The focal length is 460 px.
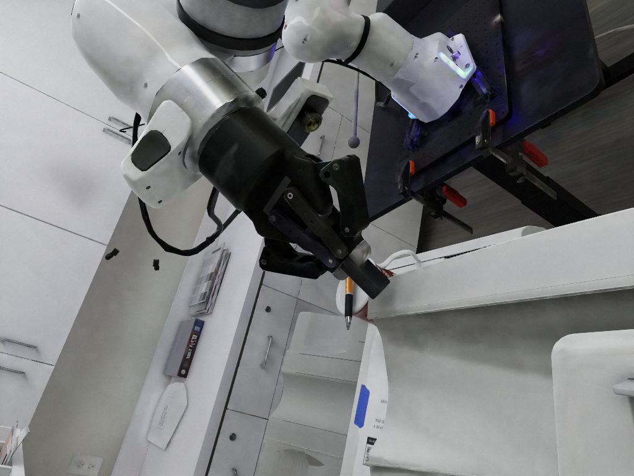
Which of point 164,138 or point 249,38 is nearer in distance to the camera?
point 164,138

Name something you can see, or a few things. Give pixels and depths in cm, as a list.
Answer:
- thick book [182, 342]: 194.0 cm
- drawer [264, 328]: 166.9 cm

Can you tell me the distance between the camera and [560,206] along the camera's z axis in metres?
1.107

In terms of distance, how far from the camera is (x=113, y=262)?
2.004 metres

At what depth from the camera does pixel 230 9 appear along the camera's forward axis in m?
0.378

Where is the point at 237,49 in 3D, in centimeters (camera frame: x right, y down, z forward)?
(-7.1, -16.8, 41.0)

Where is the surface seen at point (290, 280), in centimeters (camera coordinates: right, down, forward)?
(-10.4, 16.5, 177.5)

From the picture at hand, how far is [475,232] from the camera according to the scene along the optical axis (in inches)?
80.27

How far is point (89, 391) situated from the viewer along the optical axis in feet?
6.061

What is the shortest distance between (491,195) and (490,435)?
188.3 cm

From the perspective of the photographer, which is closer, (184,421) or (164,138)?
(164,138)

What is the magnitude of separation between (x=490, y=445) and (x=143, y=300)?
1.948 metres

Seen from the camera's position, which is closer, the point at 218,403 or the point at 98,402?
the point at 218,403

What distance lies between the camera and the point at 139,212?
6.932 ft

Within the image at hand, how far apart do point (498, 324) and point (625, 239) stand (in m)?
0.107

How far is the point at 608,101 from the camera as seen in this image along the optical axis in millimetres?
1735

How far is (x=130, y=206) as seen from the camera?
2.096 metres

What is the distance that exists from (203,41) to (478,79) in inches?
27.66
